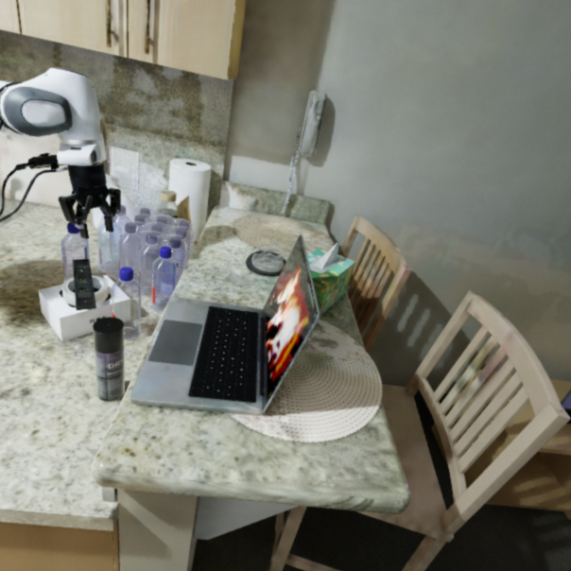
Q: Which lies at the greater depth: the wooden chair at pixel [399, 411] or the grey laptop at pixel [250, 358]?
a) the wooden chair b) the grey laptop
A: a
Q: By what amount is point [455, 141] deeper than point [26, 546]?
a) 0.78 meters b) 4.24 meters c) 1.37 meters d) 2.41 meters
A: a
Q: Which of these is closer to the viewer: point [458, 128] or point [96, 31]?
a) point [458, 128] b) point [96, 31]
A: b
Q: Which has the lower depth value, point [207, 290] or point [320, 481]?
a) point [320, 481] b) point [207, 290]
A: a
Q: Does point [181, 135] sit beyond the 0.6 meters mark from the camera?
a) No b) Yes
A: b
Q: Q: distance between point [207, 290] and the grey laptop at pixel [250, 358]?
a) 0.57 meters b) 0.28 meters c) 1.17 meters
A: b
Q: How far are the wooden chair at pixel [399, 411] and point [455, 141] from each other?
a) 0.73 meters b) 1.04 meters c) 1.49 meters d) 2.13 meters
A: b
